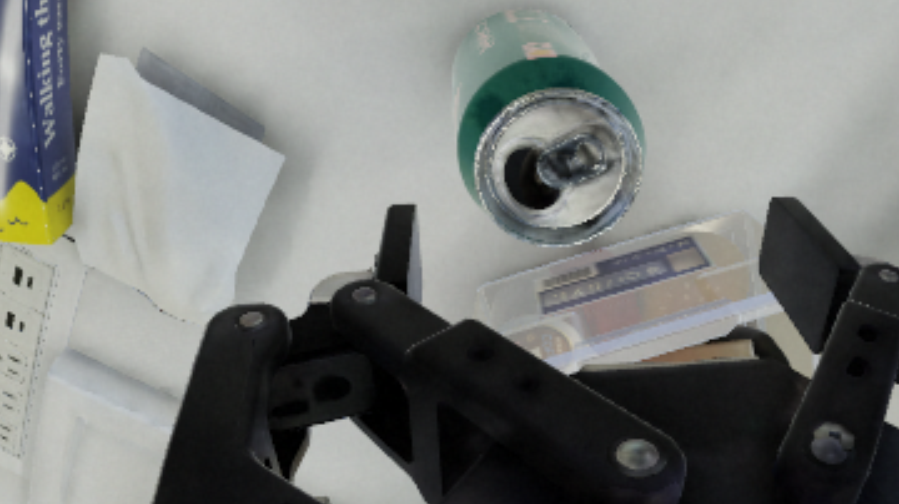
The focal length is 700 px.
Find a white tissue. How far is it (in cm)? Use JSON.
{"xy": [188, 160], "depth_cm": 29.3}
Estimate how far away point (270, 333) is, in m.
0.107
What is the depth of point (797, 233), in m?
0.144
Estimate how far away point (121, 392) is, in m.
0.390
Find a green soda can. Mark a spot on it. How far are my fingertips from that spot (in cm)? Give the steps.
Where the fingertips would meet: at (590, 211), depth ≈ 17.2 cm
Green soda can: at (558, 130), depth ≈ 21.2 cm
Ahead = object depth − fingertip depth = 21.2 − 17.2 = 4.0 cm
Right of the fingertips ≈ -0.4 cm
Down from the fingertips ≈ -2.9 cm
Distance = √(ahead² + right² + down²) = √(4.0² + (-0.4)² + (-2.9)²) = 5.0 cm
